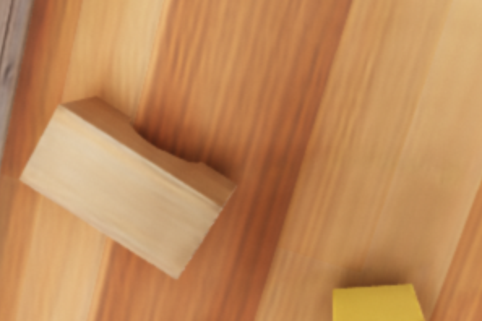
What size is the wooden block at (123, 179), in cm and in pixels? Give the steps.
Physical size ~ 6.0 cm
Edge pixels: (45, 130), (207, 232)
Size in the image = sqrt((207 - 45)**2 + (232 - 130)**2) = 191 px
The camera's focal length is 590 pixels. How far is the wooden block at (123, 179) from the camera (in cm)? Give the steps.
Distance from the camera = focal length * physical size / size in the image = 590 * 6.0 / 191 = 18.5 cm
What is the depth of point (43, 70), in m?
0.212
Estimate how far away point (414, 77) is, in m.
0.196
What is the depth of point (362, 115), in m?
0.201
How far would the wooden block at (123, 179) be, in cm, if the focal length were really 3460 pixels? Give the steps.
Distance from the camera = focal length * physical size / size in the image = 3460 * 6.0 / 191 = 108.7 cm
